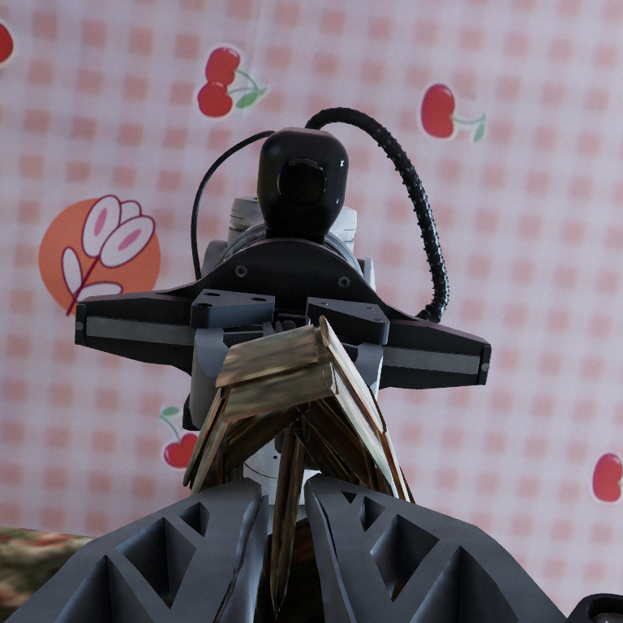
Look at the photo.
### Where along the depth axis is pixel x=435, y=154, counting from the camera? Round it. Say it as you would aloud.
twenty-seven inches

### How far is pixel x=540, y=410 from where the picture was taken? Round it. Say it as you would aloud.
twenty-eight inches

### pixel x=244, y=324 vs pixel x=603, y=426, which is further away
pixel x=603, y=426

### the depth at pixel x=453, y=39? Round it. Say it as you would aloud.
twenty-five inches

